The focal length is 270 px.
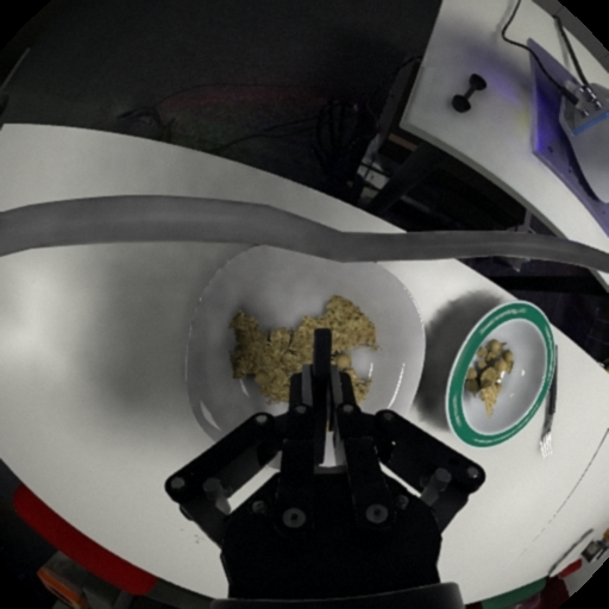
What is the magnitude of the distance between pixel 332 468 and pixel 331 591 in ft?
0.163

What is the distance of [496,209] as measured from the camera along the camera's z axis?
620 millimetres

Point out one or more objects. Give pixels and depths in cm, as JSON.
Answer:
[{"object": "fork", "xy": [552, 401], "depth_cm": 26.5}, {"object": "rice", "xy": [251, 356], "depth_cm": 25.2}, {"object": "white bowl", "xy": [514, 402], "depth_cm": 24.4}]

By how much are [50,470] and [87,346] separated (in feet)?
1.070

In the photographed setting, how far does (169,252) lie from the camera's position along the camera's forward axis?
10.01 inches

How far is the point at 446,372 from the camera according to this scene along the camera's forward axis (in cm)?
26.8

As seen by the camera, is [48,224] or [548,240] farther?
[548,240]

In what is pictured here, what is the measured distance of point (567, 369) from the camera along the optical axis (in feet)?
0.896

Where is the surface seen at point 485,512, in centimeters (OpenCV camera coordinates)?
(30.5, 35.0, 29.1)

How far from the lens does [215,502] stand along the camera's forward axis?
79 millimetres

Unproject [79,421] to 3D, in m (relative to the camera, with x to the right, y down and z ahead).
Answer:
(-0.321, 0.167, 0.269)

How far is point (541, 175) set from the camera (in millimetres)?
229

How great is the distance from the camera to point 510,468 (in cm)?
28.4

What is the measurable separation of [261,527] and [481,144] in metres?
0.368

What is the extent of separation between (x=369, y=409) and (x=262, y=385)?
107 millimetres

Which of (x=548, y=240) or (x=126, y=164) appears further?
(x=126, y=164)

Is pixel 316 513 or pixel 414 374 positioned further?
pixel 414 374

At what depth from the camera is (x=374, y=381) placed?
253 millimetres
